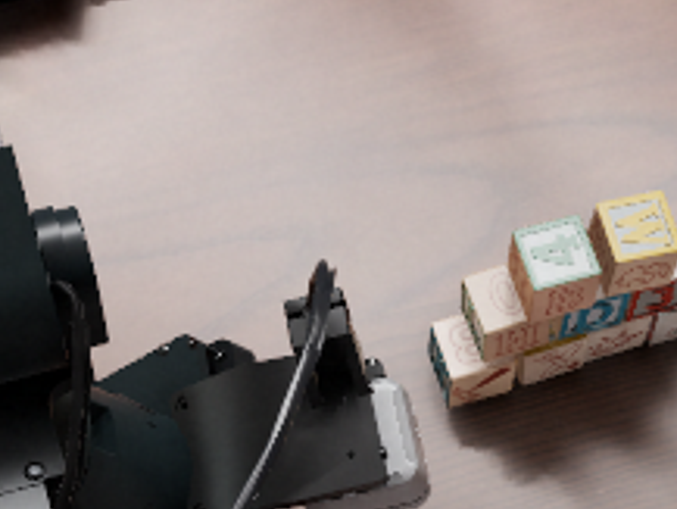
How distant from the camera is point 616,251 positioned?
909mm

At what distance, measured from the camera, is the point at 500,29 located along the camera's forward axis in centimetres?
106.9

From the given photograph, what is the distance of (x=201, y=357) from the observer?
757 millimetres

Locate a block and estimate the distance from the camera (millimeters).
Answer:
(550, 251), 909 millimeters

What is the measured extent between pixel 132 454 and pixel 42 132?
14.29 inches

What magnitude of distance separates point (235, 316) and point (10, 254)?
39.3 cm

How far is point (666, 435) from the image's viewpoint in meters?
0.969

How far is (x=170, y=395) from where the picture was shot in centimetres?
75.6

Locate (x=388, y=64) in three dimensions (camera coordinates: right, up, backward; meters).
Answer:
(0.024, 0.090, -1.059)

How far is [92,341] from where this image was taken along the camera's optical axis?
642 mm

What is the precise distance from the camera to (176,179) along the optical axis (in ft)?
3.374

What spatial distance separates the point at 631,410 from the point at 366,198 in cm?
15.8

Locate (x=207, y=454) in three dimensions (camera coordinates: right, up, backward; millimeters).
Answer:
(-43, -66, -726)

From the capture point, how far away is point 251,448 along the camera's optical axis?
0.716 metres
